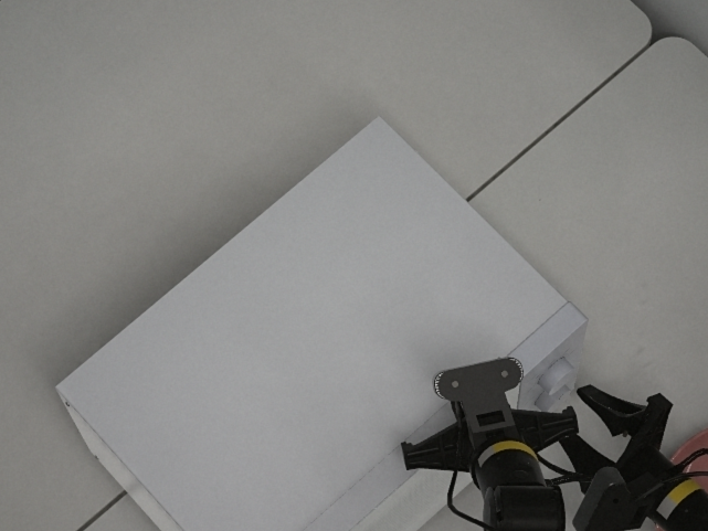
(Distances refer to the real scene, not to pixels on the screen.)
Between point [70, 320] and point [690, 160], the distance is 0.73 metres.
From the viewpoint of this photo, point [28, 145] is 2.43 metres away.
The camera is separated from point [690, 160] by 2.39 metres.
The range from the camera to point [211, 275] is 2.09 metres.
The z-distance from the camera to point [35, 496] is 2.28 metres.
From the look of it, point [595, 405] is 2.11 metres from the camera.
